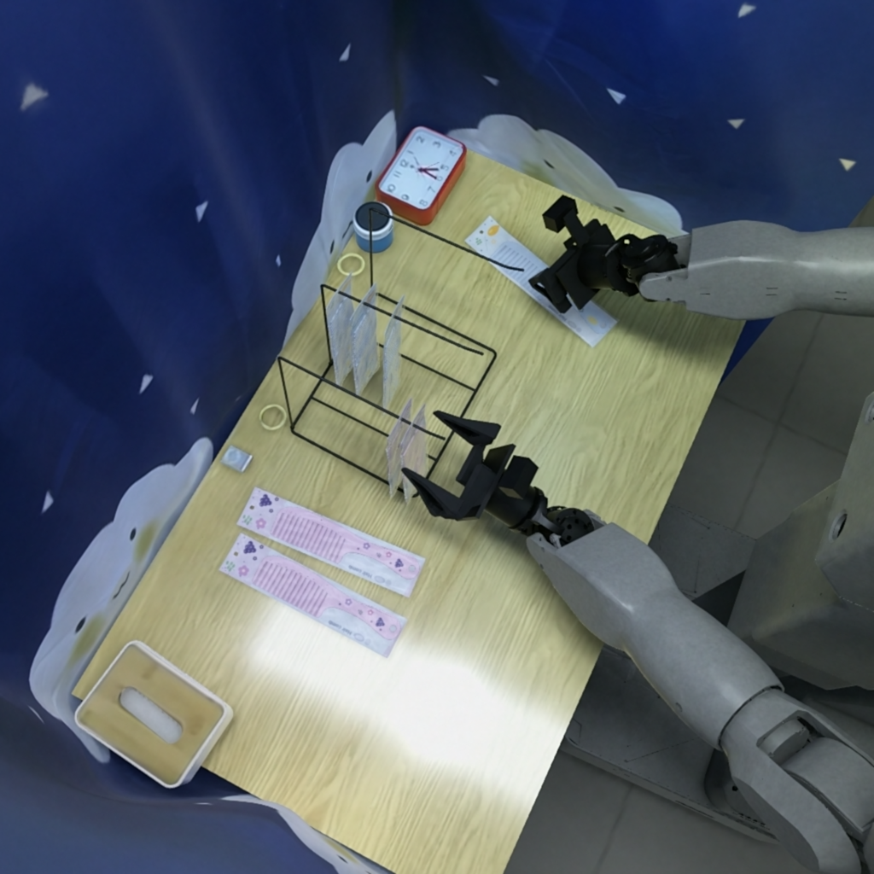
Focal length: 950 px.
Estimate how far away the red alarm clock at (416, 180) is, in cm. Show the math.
Actual size ≈ 14.8 cm
Edges: (396, 214), (445, 134)
Size in pixels = √((445 − 396)² + (214 − 134)²) = 94 px
Depth = focal length × actual size / size in pixels = 950 × 14.8 / 94 = 149.6 cm
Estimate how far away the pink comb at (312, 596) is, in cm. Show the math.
Actual size ≈ 6.1 cm
Edges: (303, 614), (324, 574)
Size in pixels = √((324 − 303)² + (614 − 574)²) = 45 px
Depth = focal length × actual size / size in pixels = 950 × 6.1 / 45 = 128.8 cm
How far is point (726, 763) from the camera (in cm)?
160.9
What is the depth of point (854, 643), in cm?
100.8
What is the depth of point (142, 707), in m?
1.207
